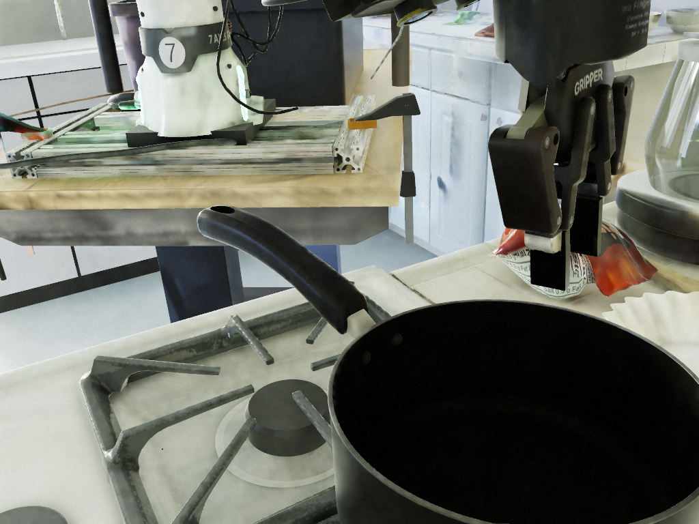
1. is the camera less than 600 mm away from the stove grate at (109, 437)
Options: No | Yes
Yes
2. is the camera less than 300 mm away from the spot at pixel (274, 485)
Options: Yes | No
No
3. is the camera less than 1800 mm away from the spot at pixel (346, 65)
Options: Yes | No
Yes
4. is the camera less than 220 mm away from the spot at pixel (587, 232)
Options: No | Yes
No
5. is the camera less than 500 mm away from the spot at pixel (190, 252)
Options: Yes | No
No
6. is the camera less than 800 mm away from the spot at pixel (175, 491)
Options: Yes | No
Yes
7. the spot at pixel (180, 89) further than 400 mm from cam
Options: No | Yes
Yes
